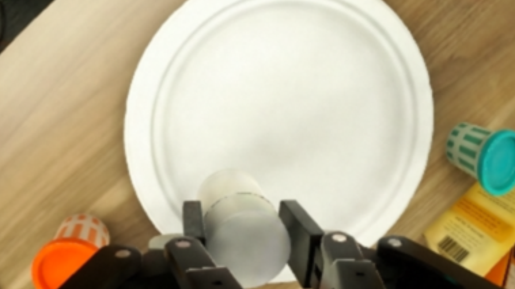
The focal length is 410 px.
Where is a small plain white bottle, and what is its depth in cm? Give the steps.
Pixel: (241, 181)
Edge pixels: (195, 197), (259, 186)
Size in the image = √((259 - 195)² + (197 - 186)²) = 65 px
Physical size ≈ 3.1 cm
Depth = focal length × physical size / size in the image = 410 × 3.1 / 65 = 19.6 cm
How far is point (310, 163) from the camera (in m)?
0.288
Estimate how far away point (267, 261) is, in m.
0.152
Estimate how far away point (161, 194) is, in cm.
26.1
